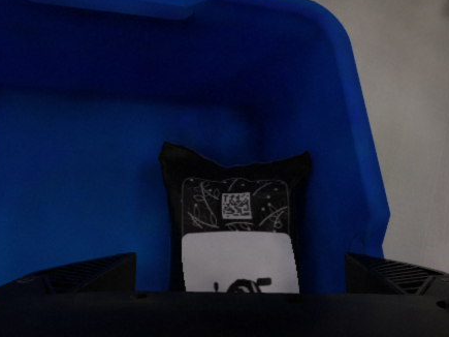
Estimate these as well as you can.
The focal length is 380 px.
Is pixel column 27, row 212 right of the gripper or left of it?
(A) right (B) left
(B)
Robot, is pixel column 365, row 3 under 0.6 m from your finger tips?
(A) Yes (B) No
(A)
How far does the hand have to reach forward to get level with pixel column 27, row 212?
0.5 in
